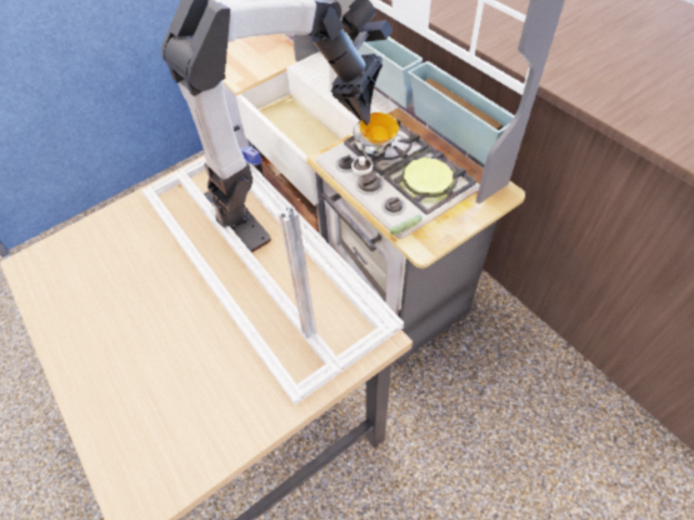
camera-nearest of point (518,273) and the yellow green plate @ (418,171):
yellow green plate @ (418,171)
point (658,495) camera distance (inches):
51
depth to point (190,290) (inches):
40
